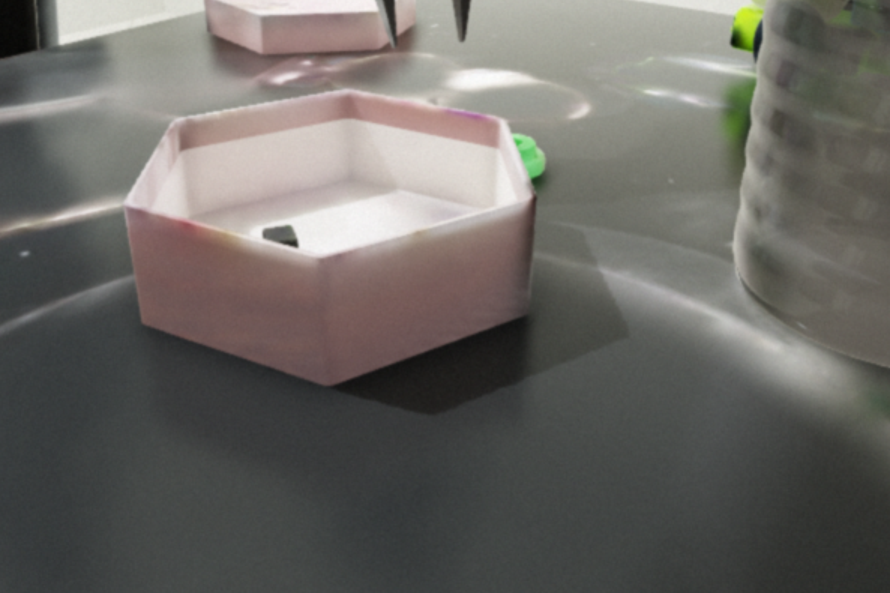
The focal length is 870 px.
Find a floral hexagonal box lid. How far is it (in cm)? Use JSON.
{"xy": [249, 18], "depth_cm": 58.6}
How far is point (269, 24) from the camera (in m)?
0.58
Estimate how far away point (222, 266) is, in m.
0.27
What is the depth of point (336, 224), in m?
0.36
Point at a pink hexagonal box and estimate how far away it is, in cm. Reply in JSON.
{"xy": [372, 234], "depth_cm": 35.0}
